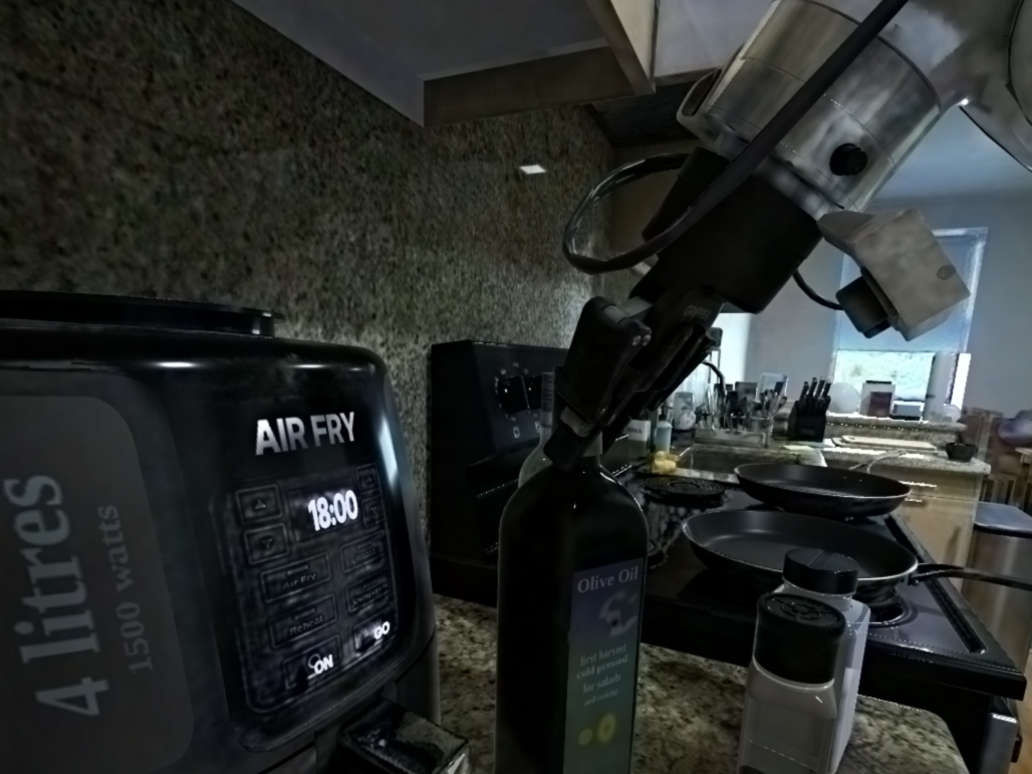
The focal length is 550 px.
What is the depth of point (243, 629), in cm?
19.1
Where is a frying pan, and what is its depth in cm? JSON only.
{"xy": [772, 488], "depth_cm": 101.6}
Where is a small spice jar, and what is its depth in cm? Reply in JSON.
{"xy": [787, 680], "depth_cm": 33.9}
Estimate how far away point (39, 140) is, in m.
0.33
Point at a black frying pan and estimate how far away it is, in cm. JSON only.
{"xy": [749, 532], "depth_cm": 83.7}
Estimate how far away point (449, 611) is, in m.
0.71
